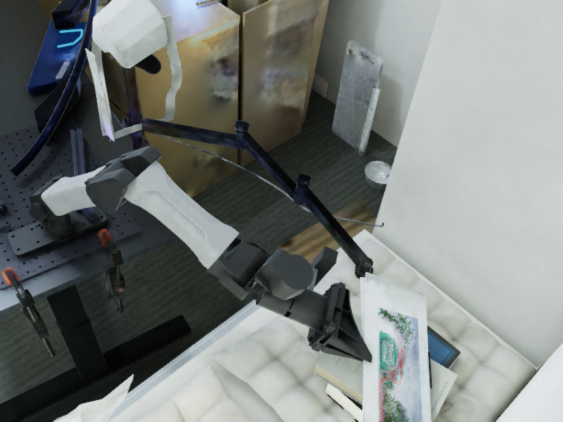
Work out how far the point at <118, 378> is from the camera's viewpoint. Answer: Close to 1.84 m.
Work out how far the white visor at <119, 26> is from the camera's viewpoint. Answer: Close to 1.12 m.
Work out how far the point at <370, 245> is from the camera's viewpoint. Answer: Close to 1.24 m.
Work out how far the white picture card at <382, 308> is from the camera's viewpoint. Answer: Close to 0.99 m.
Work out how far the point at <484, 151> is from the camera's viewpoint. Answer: Close to 0.97 m.
